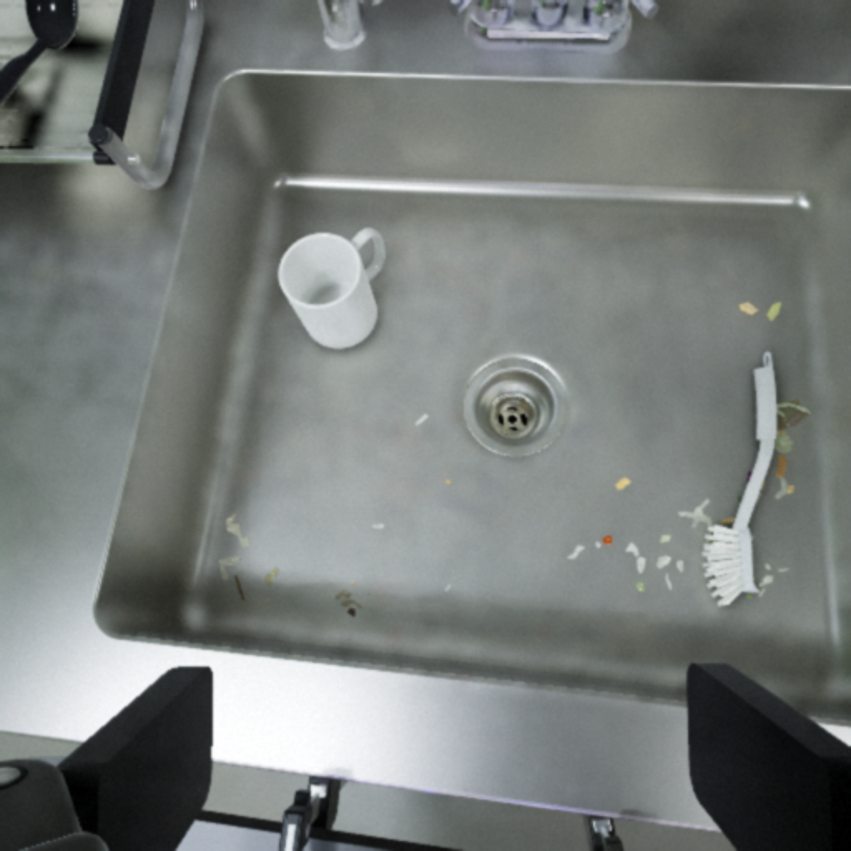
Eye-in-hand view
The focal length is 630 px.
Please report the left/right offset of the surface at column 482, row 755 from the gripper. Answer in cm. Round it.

right by 4 cm

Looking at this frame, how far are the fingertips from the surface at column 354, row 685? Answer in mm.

372 mm

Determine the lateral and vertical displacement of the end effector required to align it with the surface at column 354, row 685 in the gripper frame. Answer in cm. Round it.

left by 6 cm / down by 12 cm

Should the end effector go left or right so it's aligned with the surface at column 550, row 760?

right

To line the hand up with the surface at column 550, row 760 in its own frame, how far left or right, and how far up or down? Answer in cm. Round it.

right by 8 cm / down by 16 cm

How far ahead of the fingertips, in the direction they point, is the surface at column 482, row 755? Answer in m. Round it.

0.33 m

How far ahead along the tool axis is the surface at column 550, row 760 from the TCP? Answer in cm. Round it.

33 cm

